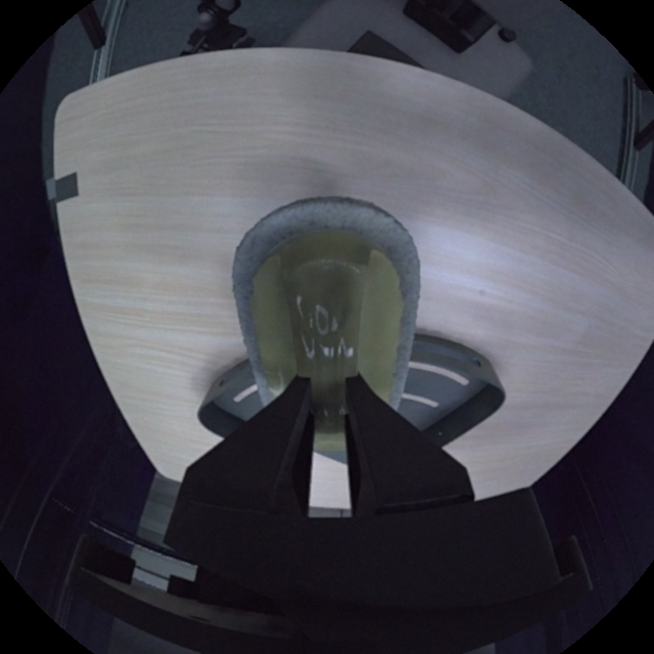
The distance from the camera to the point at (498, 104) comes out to 4.7 inches.
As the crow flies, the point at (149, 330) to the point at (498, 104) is 13.5 inches.
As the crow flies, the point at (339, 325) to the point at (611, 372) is 18.0 inches.
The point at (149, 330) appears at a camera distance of 9.0 inches.
